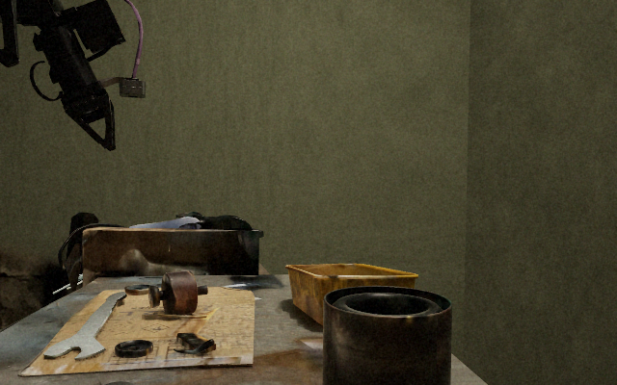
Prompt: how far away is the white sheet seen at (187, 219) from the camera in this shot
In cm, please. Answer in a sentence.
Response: That's 110.5 cm.

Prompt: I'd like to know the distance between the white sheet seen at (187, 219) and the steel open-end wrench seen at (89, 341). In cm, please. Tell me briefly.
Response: About 49.3 cm apart.

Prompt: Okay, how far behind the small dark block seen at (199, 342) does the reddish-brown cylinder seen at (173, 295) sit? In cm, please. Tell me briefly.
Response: 11.0 cm behind.

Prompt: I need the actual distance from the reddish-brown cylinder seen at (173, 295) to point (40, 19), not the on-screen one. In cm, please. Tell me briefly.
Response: Somewhere around 47.7 cm.

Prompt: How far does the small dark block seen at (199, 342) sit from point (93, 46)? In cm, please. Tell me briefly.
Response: Roughly 52.0 cm.

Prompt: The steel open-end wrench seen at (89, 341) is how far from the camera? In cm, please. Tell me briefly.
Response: Looks like 62.7 cm.

